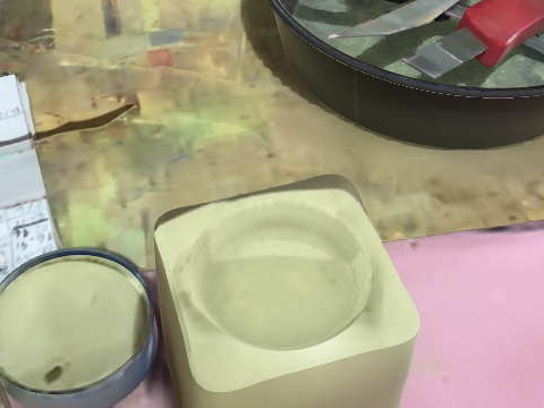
Depth estimate for the red knife seen at x=477, y=33, please. I need it in metres. Leave out the unit. Answer: 0.433
What is the depth value of the round tin seen at x=43, y=315? I need it in metres. Leave out the unit. Answer: 0.337
depth check: point x=101, y=224 vs point x=262, y=244, which is farther Answer: point x=101, y=224
